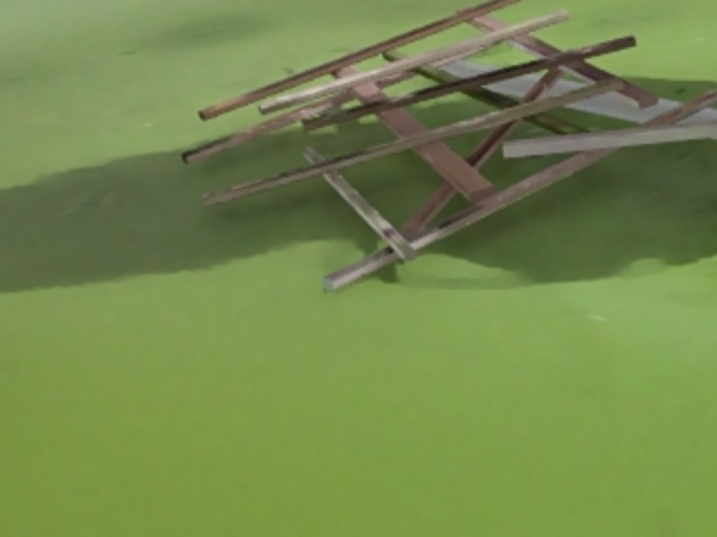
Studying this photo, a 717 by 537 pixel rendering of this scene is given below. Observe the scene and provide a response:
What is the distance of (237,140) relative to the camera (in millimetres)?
546

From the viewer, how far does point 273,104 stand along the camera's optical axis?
1.803 ft

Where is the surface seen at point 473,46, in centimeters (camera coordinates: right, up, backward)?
(3.4, 6.6, -56.4)

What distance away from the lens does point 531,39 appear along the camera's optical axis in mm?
560

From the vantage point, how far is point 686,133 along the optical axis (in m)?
0.457

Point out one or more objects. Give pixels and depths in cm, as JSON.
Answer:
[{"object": "brown stick", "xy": [486, 10], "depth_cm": 59.9}, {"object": "wooden stick", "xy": [470, 216], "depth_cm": 44.0}]

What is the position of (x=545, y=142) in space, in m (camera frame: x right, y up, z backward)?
(0.046, 0.031, -0.463)

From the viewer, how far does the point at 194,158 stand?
1.775 feet

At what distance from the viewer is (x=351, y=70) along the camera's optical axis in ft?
1.879

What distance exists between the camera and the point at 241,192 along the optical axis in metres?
0.492

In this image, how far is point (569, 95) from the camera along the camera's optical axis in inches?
19.20
